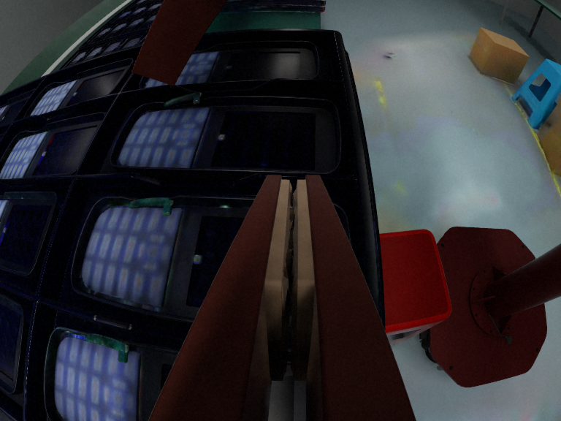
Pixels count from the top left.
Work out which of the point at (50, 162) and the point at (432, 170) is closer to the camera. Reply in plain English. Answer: That would be the point at (50, 162).
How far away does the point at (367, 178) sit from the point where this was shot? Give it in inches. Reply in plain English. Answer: Somewhere near 4.3 inches.
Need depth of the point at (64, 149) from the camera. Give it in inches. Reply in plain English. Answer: 5.8 inches.
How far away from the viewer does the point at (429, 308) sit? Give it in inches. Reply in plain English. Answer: I'd say 21.3 inches.
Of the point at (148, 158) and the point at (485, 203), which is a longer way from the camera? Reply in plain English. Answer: I think the point at (485, 203).
